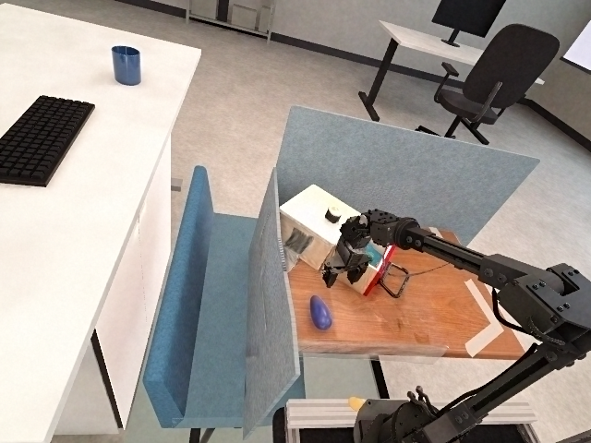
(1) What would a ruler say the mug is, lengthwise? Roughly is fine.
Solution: 5 inches.
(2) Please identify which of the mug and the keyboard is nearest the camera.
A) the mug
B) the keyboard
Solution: B
